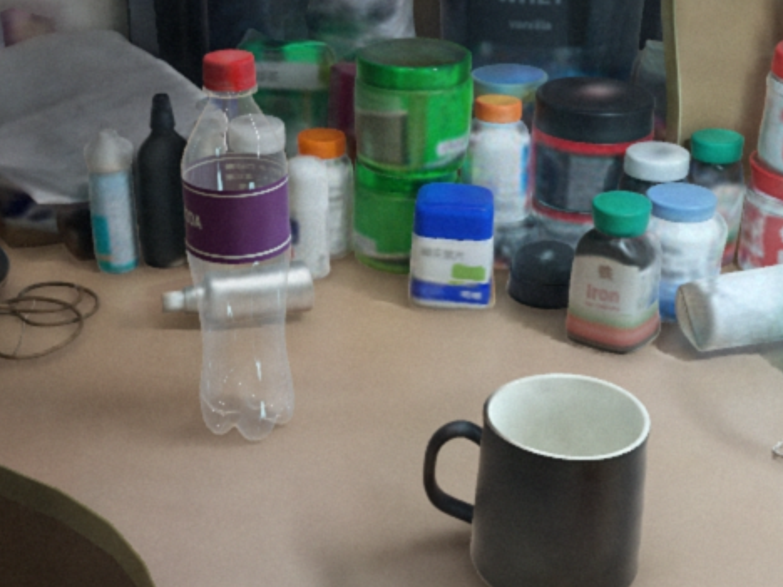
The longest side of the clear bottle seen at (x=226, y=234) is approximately 23.0 centimeters.
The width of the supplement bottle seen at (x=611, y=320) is 6.4 centimeters.
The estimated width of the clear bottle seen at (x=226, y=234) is 6.3 centimeters.
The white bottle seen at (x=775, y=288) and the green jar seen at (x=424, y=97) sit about 29.9 centimeters from each other.
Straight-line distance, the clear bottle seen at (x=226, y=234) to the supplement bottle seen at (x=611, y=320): 31.7 centimeters.
